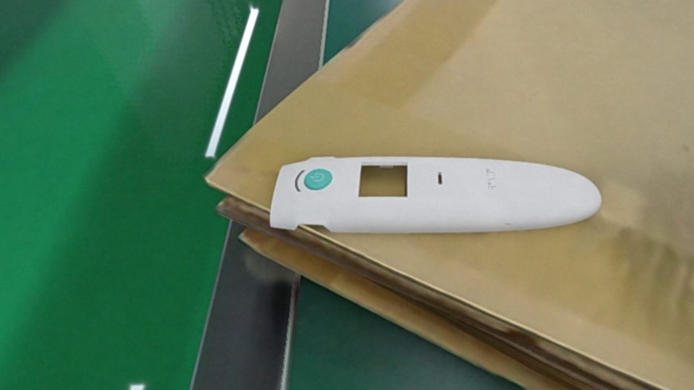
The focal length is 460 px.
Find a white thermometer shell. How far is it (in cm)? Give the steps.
Pixel: (507, 186)
Opposite edges: (273, 195), (600, 195)
Span in pixels = 600 − 273 = 327 px
Physical span ≈ 13.4 cm
Distance from the camera = focal length × physical span ÷ span in pixels = 460 × 13.4 ÷ 327 = 18.9 cm
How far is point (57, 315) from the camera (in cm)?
22.7
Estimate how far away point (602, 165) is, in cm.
20.8
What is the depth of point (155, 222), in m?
0.26
